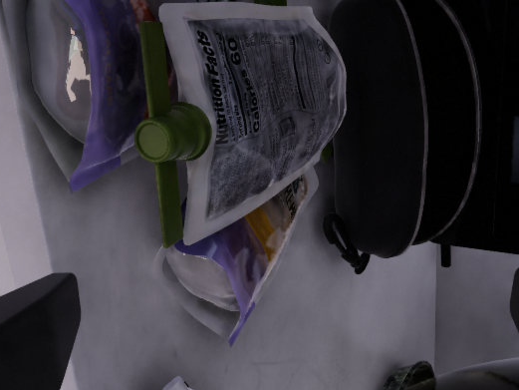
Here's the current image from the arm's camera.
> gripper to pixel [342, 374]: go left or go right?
right
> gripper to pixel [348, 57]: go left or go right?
right
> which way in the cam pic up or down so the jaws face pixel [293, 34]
up
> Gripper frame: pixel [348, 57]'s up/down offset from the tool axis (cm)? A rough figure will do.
3 centimeters up
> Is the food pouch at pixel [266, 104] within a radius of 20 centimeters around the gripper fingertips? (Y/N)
Y
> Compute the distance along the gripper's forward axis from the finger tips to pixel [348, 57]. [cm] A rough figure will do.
21 centimeters
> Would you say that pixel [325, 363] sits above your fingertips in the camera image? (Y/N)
N
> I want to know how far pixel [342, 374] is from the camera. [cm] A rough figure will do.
40 centimeters
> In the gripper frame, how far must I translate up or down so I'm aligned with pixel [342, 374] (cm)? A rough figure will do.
20 centimeters down
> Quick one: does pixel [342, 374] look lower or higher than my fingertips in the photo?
lower
